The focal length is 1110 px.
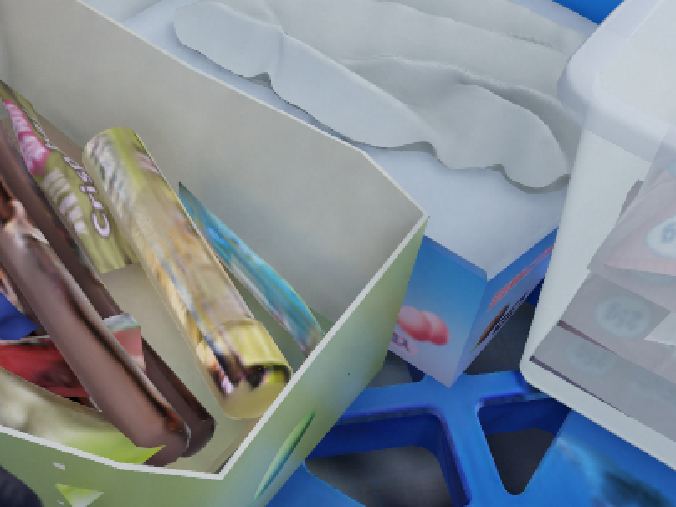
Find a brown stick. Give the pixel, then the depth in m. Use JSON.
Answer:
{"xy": [124, 412], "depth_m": 0.306}

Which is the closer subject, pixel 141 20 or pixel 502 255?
pixel 502 255

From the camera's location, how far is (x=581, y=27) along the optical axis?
0.60 m

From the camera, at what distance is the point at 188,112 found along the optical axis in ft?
1.35

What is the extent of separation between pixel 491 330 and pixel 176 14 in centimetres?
22.5

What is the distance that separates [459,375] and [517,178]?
0.375 ft

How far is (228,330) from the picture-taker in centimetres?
36.3

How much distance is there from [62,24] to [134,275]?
0.338ft

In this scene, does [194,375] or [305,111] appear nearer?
[194,375]

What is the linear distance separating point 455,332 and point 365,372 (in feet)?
0.12

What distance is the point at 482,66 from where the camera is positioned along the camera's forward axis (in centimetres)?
53.2

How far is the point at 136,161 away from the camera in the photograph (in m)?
0.41

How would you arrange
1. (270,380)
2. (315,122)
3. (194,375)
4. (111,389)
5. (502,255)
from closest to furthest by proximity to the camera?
(111,389) → (270,380) → (194,375) → (502,255) → (315,122)

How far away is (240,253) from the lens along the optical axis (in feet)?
1.32

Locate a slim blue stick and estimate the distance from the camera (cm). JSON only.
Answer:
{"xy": [307, 340], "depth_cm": 38.7}

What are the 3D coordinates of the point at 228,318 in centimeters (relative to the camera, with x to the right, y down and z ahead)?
(-3.6, 2.1, 36.7)

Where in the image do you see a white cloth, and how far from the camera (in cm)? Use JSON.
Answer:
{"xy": [395, 39], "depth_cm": 53.1}

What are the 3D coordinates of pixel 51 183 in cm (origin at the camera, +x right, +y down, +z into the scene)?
(-10.3, -2.5, 40.3)

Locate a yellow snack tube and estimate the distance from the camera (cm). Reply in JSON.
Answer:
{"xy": [256, 362], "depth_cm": 35.5}

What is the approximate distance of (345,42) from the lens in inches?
21.02

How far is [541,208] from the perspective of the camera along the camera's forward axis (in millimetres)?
496
